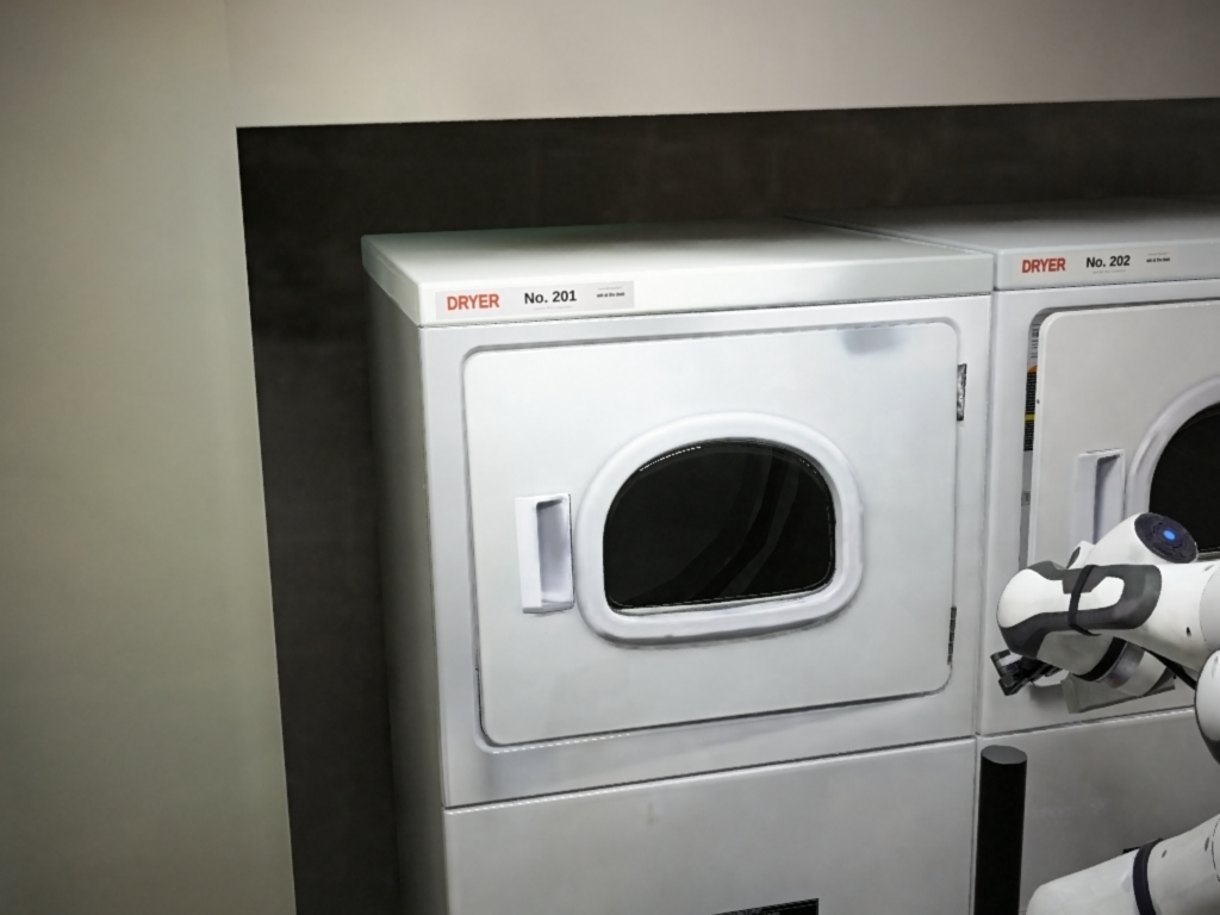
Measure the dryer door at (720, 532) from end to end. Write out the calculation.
Real size ≈ 58.5 cm
Opposite edges: (471, 549), (954, 517)
Size in the image = √((954 - 471)² + (549 - 517)²) = 484 px
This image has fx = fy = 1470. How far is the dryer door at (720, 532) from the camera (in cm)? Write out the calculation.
Distance = focal length × real size / size in the image = 1470 × 58.5 / 484 = 177.7 cm
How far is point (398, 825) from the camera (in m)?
2.439
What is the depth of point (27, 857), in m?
1.604
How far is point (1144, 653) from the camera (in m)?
1.444
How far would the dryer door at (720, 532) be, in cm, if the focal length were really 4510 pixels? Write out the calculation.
Distance = focal length × real size / size in the image = 4510 × 58.5 / 484 = 545.1 cm
